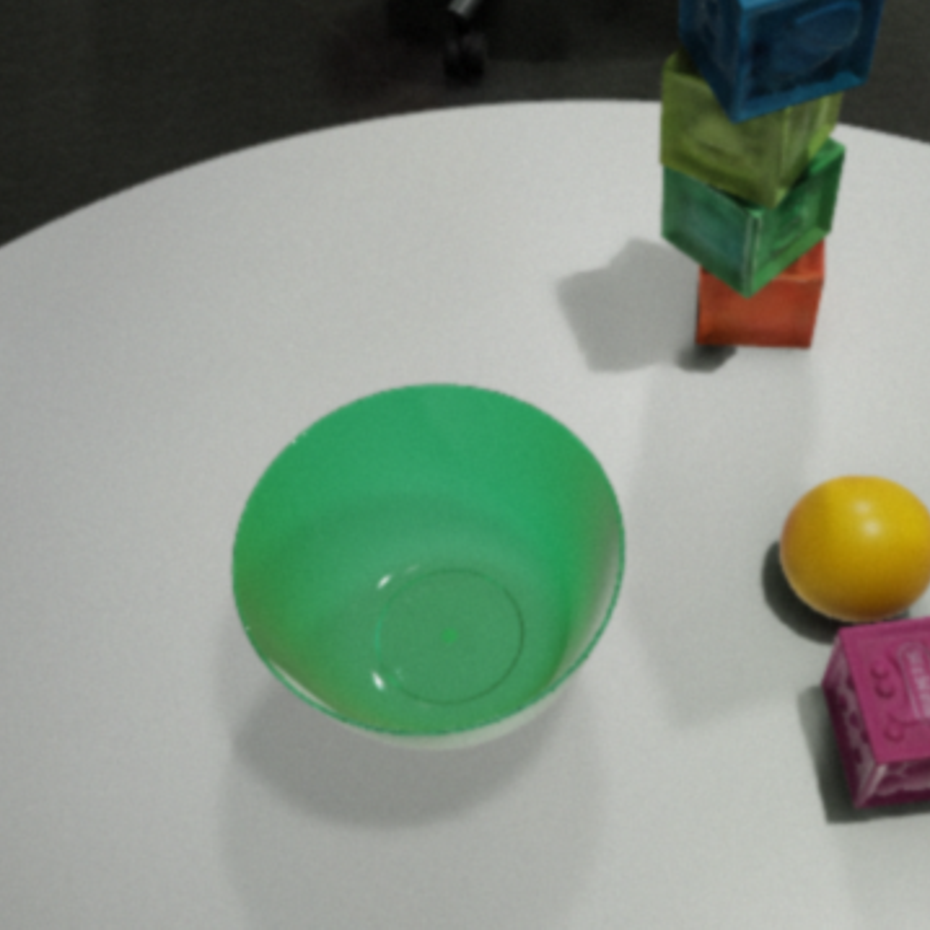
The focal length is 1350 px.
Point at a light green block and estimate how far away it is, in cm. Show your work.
Position in the image: (700, 130)
Endpoints: (661, 107), (815, 153)
Size in pixels = √((815 − 661)² + (153 − 107)²) = 161 px
Real size ≈ 6.9 cm
Depth = focal length × real size ÷ size in pixels = 1350 × 6.9 ÷ 161 = 57.9 cm
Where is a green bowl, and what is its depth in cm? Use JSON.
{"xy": [433, 540], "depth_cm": 60.6}
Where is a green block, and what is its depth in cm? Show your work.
Position in the image: (742, 257)
Endpoints: (666, 239), (833, 209)
Size in pixels = √((833 − 666)² + (239 − 209)²) = 170 px
Real size ≈ 7.3 cm
Depth = focal length × real size ÷ size in pixels = 1350 × 7.3 ÷ 170 = 58.0 cm
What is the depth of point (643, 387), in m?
0.643
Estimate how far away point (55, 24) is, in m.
2.005
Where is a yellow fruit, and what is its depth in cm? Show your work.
Position in the image: (853, 537)
Endpoints: (860, 477), (860, 621)
Size in pixels = 621 − 477 = 144 px
Real size ≈ 5.8 cm
Depth = focal length × real size ÷ size in pixels = 1350 × 5.8 ÷ 144 = 54.4 cm
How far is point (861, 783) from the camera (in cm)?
52.3
